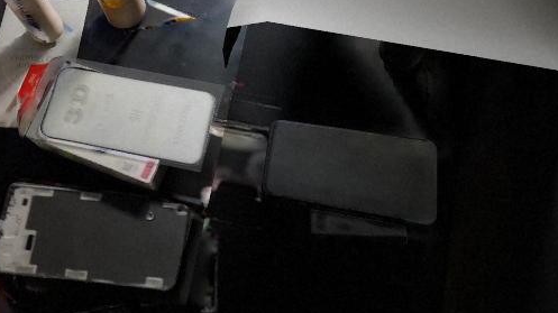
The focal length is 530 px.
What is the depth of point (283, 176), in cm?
45.0
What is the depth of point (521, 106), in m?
0.342
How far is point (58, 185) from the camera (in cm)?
45.8
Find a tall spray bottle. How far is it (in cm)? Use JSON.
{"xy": [130, 8], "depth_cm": 49.2}
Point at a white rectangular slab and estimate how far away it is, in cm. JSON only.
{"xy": [177, 114], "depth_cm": 44.8}
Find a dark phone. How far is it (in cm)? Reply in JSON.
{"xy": [401, 180], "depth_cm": 44.1}
